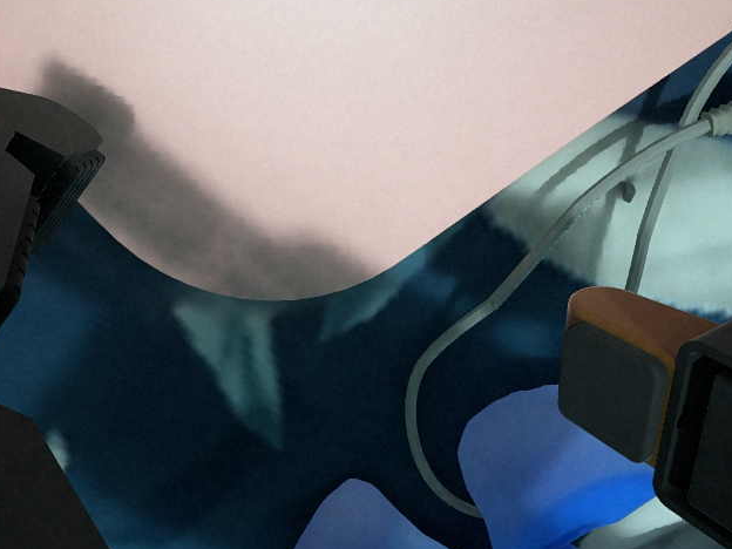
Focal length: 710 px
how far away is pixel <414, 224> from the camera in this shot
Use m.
0.206 m
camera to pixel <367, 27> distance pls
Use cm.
17.9 cm
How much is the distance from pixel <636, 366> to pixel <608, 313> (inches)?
0.6 in
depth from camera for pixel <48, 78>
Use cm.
17.5 cm
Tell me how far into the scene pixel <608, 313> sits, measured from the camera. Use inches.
5.4 in
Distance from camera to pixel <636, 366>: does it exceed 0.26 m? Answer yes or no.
no
